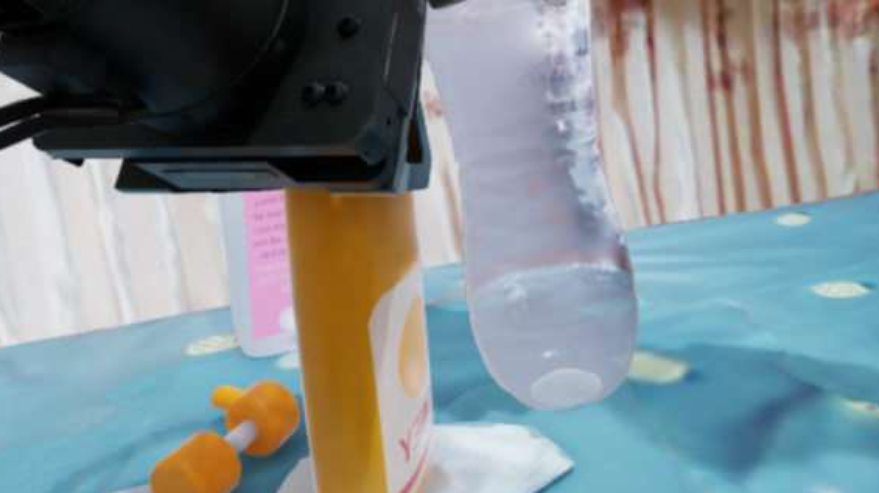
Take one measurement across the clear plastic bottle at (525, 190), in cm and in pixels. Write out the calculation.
Physical span ≈ 7.6 cm
Edge pixels: (460, 201), (606, 177)
Apparent span = √((606 - 460)² + (201 - 177)²) = 148 px
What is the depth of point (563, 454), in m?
0.28
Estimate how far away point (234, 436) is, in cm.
28.9
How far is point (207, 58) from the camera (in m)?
0.14
